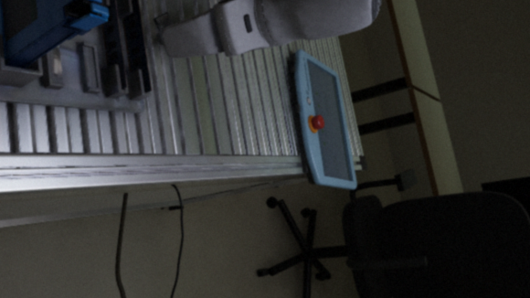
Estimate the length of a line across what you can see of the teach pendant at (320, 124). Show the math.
Physical size: about 30.1 cm
Edges: (309, 54), (331, 187)
Size in pixels = sqrt((331 - 309)^2 + (187 - 54)^2) = 135 px
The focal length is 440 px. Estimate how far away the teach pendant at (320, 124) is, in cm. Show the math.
Depth = focal length * physical size / size in pixels = 440 * 30.1 / 135 = 98.1 cm
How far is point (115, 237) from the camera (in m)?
1.459
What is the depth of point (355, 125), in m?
1.225
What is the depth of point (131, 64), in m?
0.554
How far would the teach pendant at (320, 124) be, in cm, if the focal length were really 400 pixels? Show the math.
Depth = focal length * physical size / size in pixels = 400 * 30.1 / 135 = 89.2 cm
